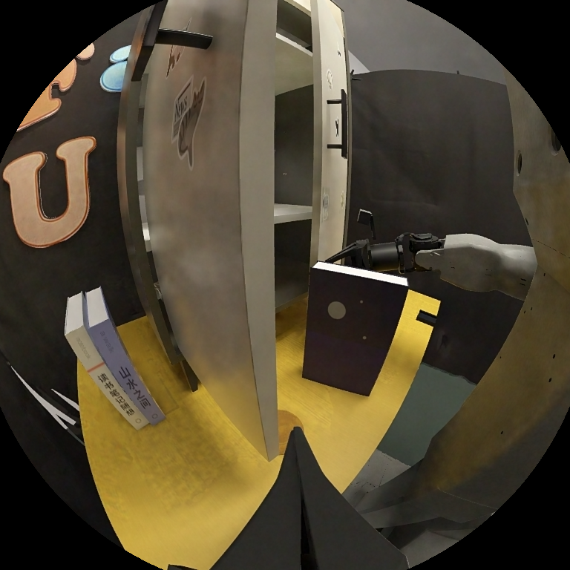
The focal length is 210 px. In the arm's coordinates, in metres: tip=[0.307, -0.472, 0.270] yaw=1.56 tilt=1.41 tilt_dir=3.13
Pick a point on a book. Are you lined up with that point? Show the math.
Book: at (358, 353)
Where the gripper would land, going straight down: (286, 499)
Offset right in the picture ≈ 0.133 m
Offset up in the picture ≈ 0.228 m
Picture right, in the arm's axes = (cos(yaw), sin(yaw)) = (cos(1.56), sin(1.56)) = (0.011, 1.000)
Picture up, in the arm's axes = (-sin(yaw), cos(yaw)) = (-1.000, 0.011)
Move = offset right × picture right + offset up × picture up = 0.133 × (0.011, 1.000) + 0.228 × (-1.000, 0.011) = (-0.227, 0.136) m
Goal = tip + move = (0.307, -0.472) + (-0.227, 0.136) = (0.080, -0.336) m
Distance to move = √((-0.227)² + 0.136²) = 0.265 m
Lined up (within 0.02 m)? 0.265 ≥ 0.02, so no
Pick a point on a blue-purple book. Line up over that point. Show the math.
Blue-purple book: at (120, 370)
Where the gripper would land, going straight down: (286, 499)
Offset right in the picture ≈ -0.260 m
Offset up in the picture ≈ 0.118 m
Picture right, in the arm's axes = (cos(yaw), sin(yaw)) = (cos(1.56), sin(1.56)) = (0.011, 1.000)
Picture up, in the arm's axes = (-sin(yaw), cos(yaw)) = (-1.000, 0.011)
Move = offset right × picture right + offset up × picture up = -0.260 × (0.011, 1.000) + 0.118 × (-1.000, 0.011) = (-0.121, -0.259) m
Goal = tip + move = (0.307, -0.472) + (-0.121, -0.259) = (0.186, -0.731) m
Distance to move = √((-0.121)² + (-0.259)²) = 0.286 m
Already lined up (within 0.02 m)? 0.286 ≥ 0.02, so no
